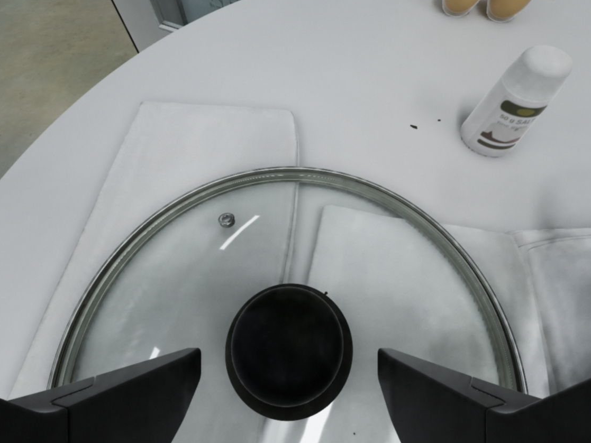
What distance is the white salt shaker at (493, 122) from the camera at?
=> About 21.2 centimeters
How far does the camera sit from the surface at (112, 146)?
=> About 24.5 centimeters
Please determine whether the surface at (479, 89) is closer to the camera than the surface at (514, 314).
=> No
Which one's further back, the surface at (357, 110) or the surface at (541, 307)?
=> The surface at (357, 110)
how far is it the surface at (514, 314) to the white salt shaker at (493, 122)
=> About 13.6 centimeters
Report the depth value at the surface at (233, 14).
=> About 33.3 centimeters
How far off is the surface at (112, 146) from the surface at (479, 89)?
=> About 33.0 centimeters
